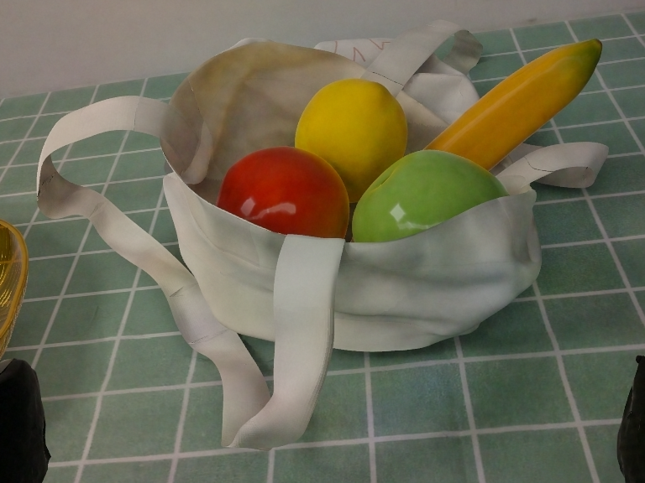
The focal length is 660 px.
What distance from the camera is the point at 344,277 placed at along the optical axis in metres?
0.302

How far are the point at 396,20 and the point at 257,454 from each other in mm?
414

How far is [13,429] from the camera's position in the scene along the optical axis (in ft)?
0.339

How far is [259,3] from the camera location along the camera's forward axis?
0.576 metres

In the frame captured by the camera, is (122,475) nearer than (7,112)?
Yes

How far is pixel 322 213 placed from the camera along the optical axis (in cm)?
32.7

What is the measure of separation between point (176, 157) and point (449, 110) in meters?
0.186

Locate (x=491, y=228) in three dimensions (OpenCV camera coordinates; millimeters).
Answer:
(71, -5, 278)

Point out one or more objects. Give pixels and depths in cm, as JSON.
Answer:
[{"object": "yellow banana", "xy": [561, 80], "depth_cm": 34.9}]

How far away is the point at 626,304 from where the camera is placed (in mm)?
346

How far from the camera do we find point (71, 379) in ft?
1.194

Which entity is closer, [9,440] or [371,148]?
[9,440]

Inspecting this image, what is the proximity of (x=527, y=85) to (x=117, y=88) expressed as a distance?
1.293ft

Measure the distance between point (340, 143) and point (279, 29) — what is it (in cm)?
27.4

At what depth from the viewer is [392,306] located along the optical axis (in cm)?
30.7

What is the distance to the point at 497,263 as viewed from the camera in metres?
0.282

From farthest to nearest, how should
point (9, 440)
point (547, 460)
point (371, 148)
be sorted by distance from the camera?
1. point (371, 148)
2. point (547, 460)
3. point (9, 440)

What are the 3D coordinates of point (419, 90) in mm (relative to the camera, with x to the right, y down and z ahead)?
(62, -96, 425)
